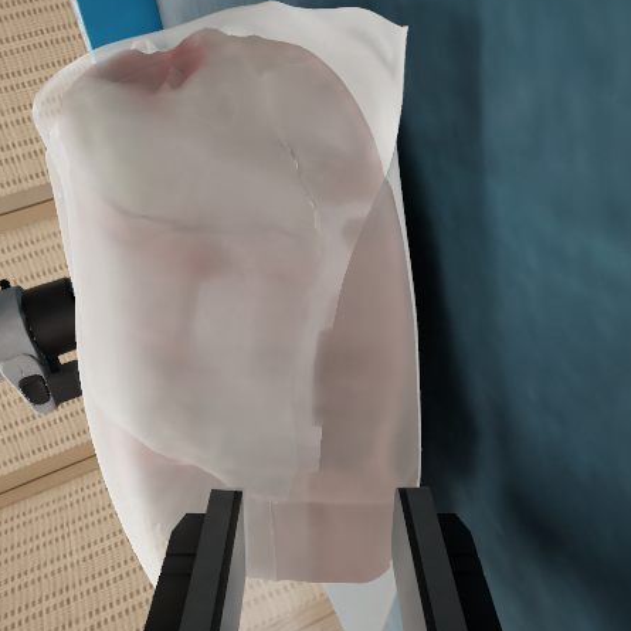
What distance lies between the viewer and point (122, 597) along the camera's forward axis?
1014 millimetres

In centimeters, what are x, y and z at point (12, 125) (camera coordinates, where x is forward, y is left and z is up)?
(118.8, 58.4, 36.6)

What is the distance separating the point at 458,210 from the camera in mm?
116

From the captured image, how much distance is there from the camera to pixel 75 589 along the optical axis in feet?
3.405

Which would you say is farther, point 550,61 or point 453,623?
point 453,623

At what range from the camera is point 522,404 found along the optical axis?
11.9cm

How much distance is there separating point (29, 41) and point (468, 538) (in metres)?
1.357

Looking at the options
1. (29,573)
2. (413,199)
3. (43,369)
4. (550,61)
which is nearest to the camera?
(550,61)

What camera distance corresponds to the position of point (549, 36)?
0.079 m

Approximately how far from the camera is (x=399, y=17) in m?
0.112

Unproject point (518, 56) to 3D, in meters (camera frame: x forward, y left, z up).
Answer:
(0.086, -0.028, 0.036)

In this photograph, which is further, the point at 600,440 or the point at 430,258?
the point at 430,258

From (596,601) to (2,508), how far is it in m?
1.283

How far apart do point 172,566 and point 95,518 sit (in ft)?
3.716

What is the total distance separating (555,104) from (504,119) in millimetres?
12

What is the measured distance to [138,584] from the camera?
1.027 meters

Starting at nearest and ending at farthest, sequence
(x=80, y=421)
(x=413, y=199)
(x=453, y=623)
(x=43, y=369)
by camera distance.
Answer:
(x=453, y=623), (x=413, y=199), (x=43, y=369), (x=80, y=421)

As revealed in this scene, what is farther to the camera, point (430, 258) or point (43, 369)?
point (43, 369)

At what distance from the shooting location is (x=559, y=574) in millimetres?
129

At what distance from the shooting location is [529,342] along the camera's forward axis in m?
0.109

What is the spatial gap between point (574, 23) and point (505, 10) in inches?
0.54

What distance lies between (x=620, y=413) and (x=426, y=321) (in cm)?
6.1

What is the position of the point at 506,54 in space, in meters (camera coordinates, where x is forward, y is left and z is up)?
(0.088, -0.027, 0.037)
